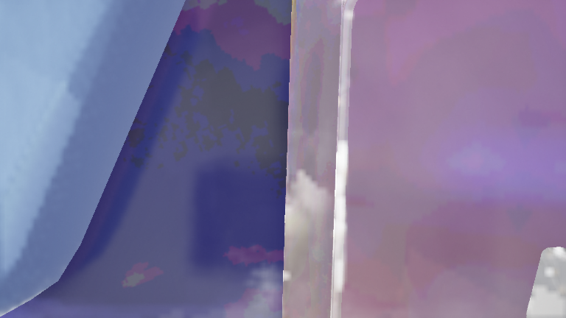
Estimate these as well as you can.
Query: How far are the gripper fingertips from the spot at (51,184)?
Options: 76 millimetres | 41 millimetres
Result: 76 millimetres
Query: How far are the gripper fingertips from the spot at (311,104)?
Options: 81 millimetres | 45 millimetres
Result: 81 millimetres
Query: How far are the gripper fingertips from the spot at (497,258)?
Options: 175 millimetres | 84 millimetres
Result: 84 millimetres
